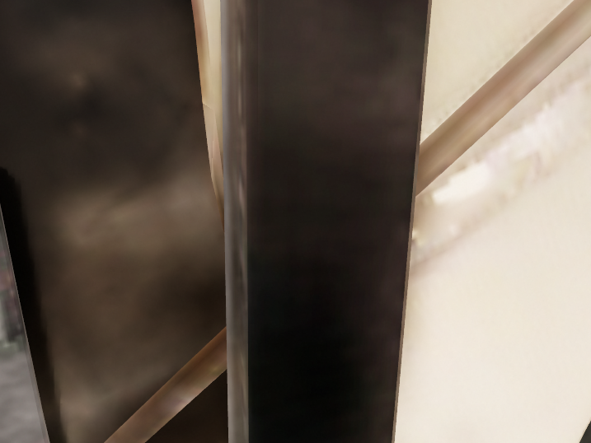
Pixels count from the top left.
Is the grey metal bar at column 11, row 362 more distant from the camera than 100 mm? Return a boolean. True
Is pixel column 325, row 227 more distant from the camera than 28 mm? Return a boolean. True
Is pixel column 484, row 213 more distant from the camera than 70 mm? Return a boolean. True
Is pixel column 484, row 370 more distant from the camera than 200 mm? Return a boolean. False
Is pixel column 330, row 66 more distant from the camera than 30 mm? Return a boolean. True
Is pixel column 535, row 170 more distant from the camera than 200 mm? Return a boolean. False
